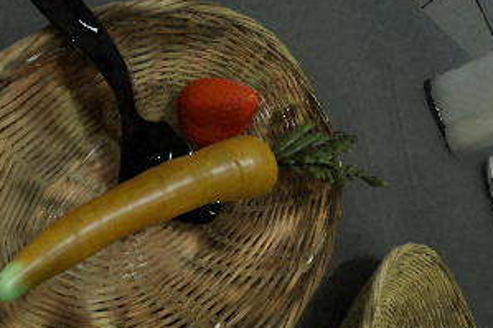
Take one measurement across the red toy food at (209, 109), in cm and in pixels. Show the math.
Physical size ≈ 4.8 cm
Opposite edges: (176, 122), (255, 93)
Size in pixels = √((255 − 176)² + (122 − 93)²) = 84 px
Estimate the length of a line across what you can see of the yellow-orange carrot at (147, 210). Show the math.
Physical size ≈ 18.7 cm
Opposite edges: (19, 250), (357, 146)
Size in pixels = √((357 − 19)² + (250 − 146)²) = 354 px
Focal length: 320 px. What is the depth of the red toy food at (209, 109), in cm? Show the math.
Depth = focal length × physical size ÷ size in pixels = 320 × 4.8 ÷ 84 = 18.3 cm
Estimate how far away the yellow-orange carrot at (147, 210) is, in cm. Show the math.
Depth = focal length × physical size ÷ size in pixels = 320 × 18.7 ÷ 354 = 16.9 cm
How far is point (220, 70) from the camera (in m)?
0.22
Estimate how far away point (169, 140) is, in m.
0.19
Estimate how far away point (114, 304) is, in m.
0.15
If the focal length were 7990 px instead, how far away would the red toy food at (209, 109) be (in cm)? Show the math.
Depth = focal length × physical size ÷ size in pixels = 7990 × 4.8 ÷ 84 = 456.6 cm
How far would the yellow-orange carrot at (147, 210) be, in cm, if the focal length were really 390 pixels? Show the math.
Depth = focal length × physical size ÷ size in pixels = 390 × 18.7 ÷ 354 = 20.6 cm
